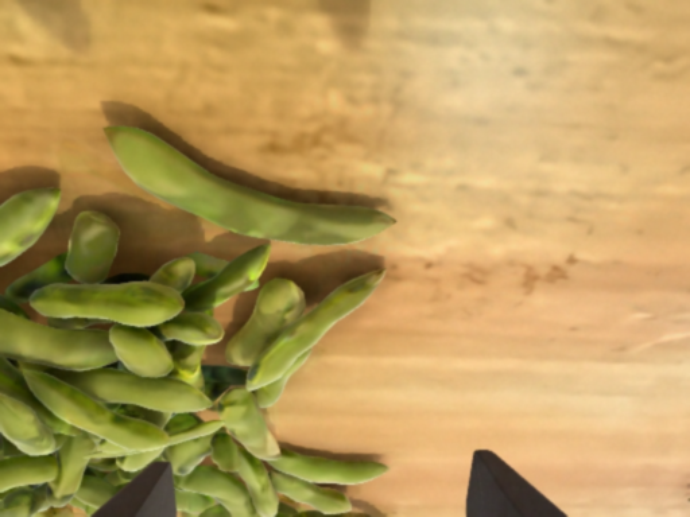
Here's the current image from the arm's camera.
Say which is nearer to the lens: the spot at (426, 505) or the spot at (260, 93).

spot at (260, 93)

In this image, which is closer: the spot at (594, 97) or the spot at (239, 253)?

spot at (594, 97)

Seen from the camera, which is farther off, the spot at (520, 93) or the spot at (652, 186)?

spot at (652, 186)

